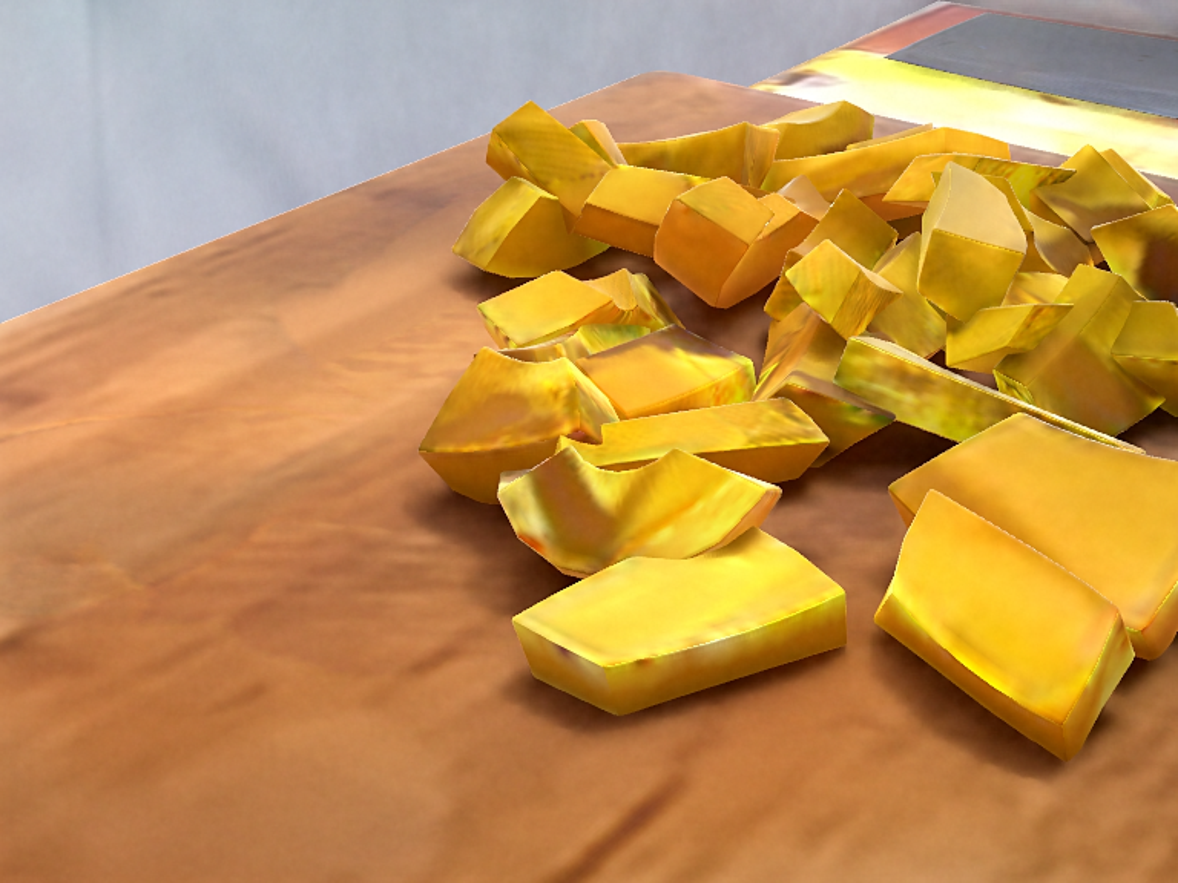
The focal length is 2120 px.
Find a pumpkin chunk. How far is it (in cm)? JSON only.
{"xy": [1072, 350], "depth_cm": 38.7}
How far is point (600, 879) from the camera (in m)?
0.270
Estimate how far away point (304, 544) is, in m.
0.348
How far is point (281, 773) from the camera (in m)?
0.289
